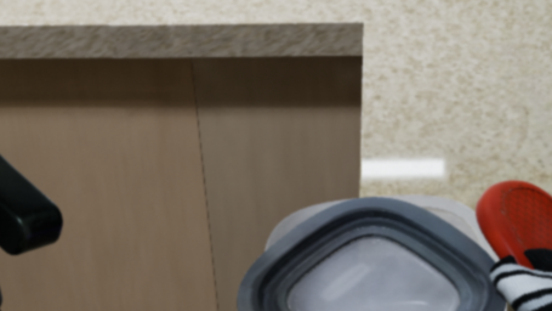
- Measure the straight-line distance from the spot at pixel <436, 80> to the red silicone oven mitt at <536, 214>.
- 0.24 m
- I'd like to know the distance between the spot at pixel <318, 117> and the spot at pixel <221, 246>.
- 0.20 m
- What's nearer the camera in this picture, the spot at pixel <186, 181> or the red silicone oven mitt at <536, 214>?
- The red silicone oven mitt at <536, 214>
